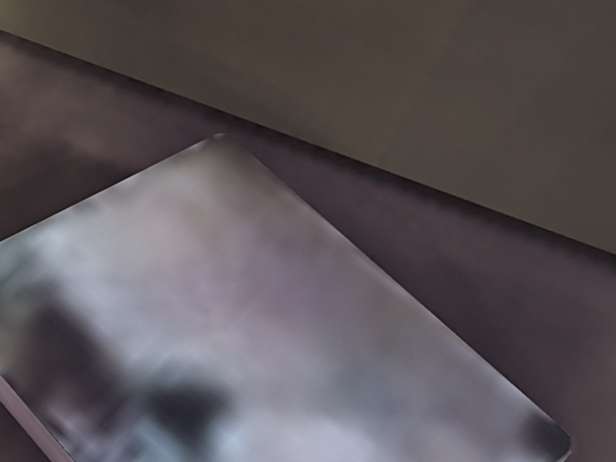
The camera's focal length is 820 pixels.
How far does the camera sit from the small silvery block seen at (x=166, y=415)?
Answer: 15.0 cm.
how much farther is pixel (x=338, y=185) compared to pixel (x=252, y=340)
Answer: 5.6 cm.
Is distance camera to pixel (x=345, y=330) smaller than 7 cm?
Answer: No.
